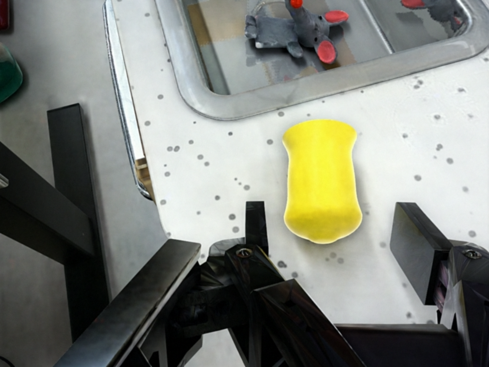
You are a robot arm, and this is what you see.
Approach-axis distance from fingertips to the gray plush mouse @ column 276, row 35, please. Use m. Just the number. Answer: 0.181
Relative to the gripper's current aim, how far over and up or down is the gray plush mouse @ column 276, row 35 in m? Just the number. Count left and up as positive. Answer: [0.012, 0.064]
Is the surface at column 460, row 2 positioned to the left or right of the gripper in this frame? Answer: right
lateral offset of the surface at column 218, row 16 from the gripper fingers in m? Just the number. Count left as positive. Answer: 0.057
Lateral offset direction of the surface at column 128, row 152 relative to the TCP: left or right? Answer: left
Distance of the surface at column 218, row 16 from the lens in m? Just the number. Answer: 0.340
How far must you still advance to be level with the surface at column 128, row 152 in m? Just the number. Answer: 0.197
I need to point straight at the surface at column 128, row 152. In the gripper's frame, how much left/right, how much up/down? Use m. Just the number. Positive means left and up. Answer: [0.138, -0.034]
